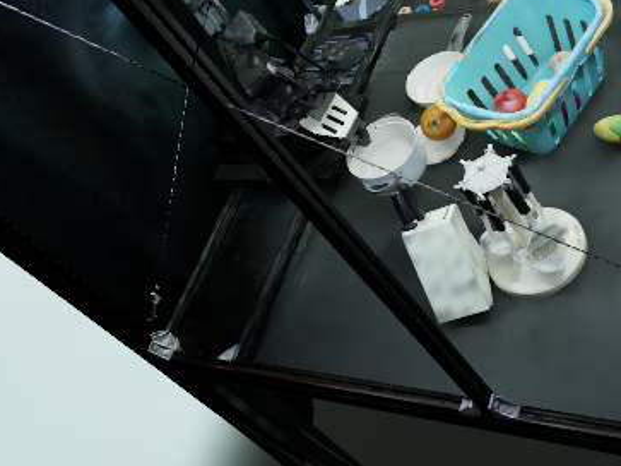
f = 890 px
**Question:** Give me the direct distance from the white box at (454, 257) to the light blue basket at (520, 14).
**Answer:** about 0.44 meters

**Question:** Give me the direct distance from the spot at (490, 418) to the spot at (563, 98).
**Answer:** about 0.47 meters

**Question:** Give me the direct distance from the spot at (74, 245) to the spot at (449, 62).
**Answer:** about 0.70 meters

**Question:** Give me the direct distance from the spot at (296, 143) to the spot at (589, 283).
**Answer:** about 0.55 meters

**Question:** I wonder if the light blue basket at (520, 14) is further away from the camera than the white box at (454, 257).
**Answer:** yes

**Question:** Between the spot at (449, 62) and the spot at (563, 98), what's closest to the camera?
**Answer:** the spot at (563, 98)

